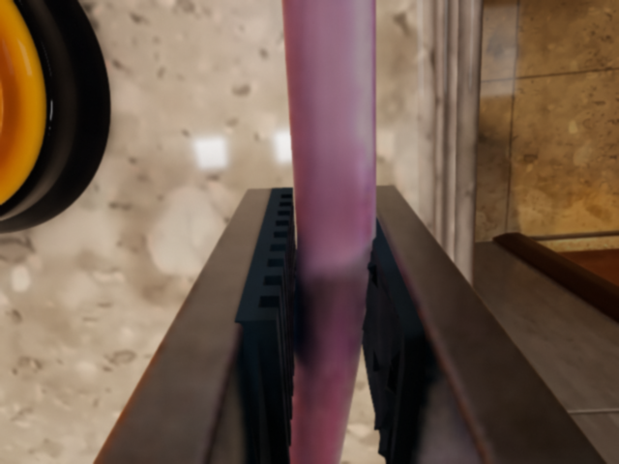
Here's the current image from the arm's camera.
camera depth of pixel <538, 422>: 1.0 in
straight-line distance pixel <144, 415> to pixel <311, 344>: 1.3 in
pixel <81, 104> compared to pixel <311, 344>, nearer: Pixel <311, 344>
